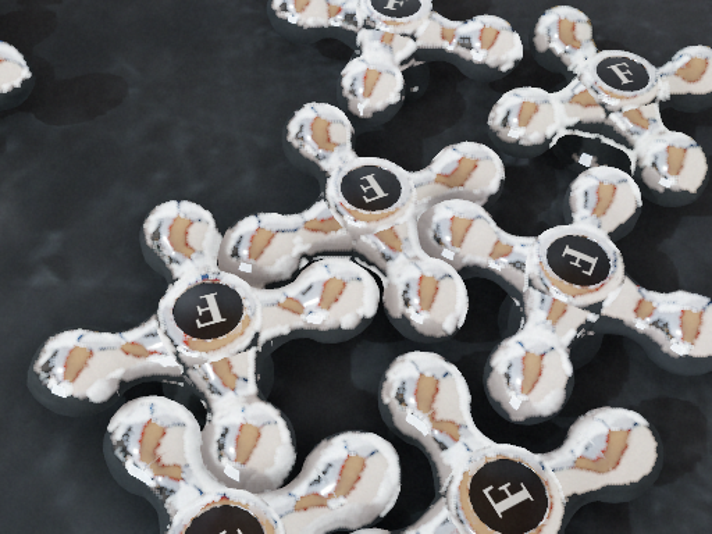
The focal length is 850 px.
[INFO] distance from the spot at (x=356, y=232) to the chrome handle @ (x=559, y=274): 4.1 centimeters.
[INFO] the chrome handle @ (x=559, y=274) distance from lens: 16.5 centimeters.
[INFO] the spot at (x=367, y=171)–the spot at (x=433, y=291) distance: 3.2 centimeters.
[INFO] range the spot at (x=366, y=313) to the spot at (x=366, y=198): 2.5 centimeters.
